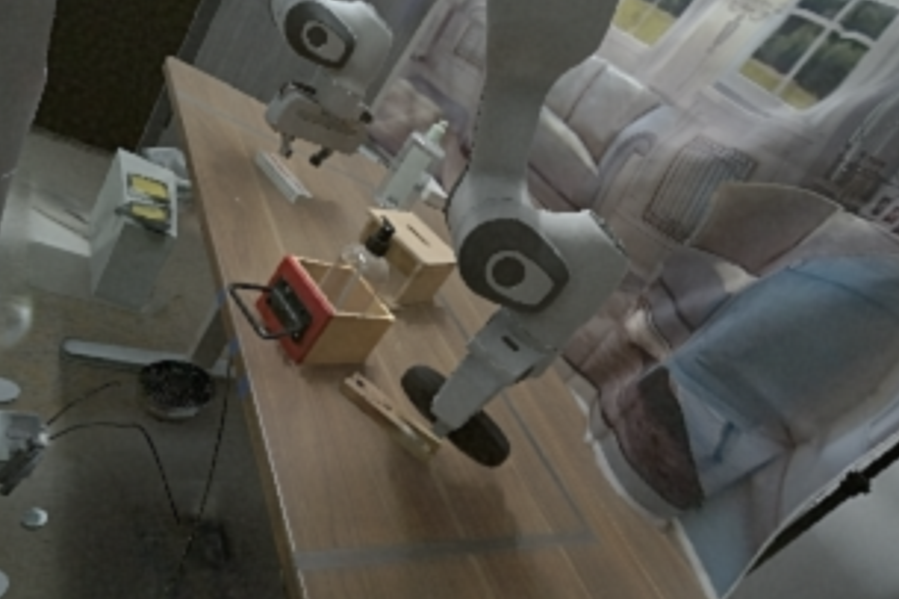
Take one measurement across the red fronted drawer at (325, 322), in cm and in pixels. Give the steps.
Physical span ≈ 16.3 cm
Endpoints: (268, 280), (367, 354)
Span in pixels = √((367 − 268)² + (354 − 280)²) = 124 px
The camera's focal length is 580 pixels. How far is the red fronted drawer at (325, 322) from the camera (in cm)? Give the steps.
Depth = focal length × physical span / span in pixels = 580 × 16.3 / 124 = 76.2 cm
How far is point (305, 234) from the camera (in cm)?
103.6
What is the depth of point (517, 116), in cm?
58.8
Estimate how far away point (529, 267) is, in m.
0.552
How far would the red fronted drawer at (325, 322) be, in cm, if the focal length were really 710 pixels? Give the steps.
Depth = focal length × physical span / span in pixels = 710 × 16.3 / 124 = 93.3 cm
